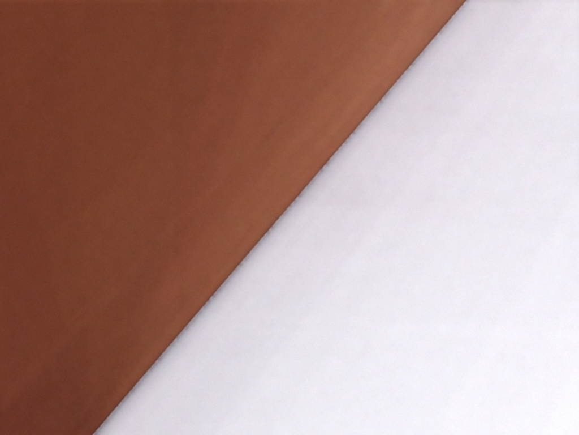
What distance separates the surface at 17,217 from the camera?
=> 23 centimeters
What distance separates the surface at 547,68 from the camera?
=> 47 centimeters
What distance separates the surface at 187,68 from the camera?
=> 28 centimeters
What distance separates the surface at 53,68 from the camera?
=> 22 centimeters
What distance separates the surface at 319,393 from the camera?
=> 34 centimeters
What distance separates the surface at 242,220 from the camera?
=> 35 centimeters
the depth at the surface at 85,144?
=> 25 centimeters
